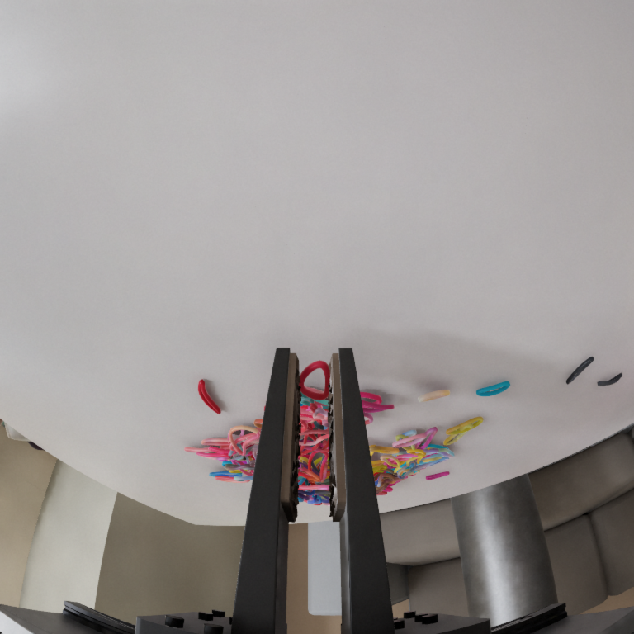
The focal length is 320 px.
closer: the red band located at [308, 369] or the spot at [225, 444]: the red band located at [308, 369]
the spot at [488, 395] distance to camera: 14.4 centimetres
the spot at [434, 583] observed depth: 94.3 centimetres
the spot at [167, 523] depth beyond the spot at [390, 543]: 36.2 centimetres
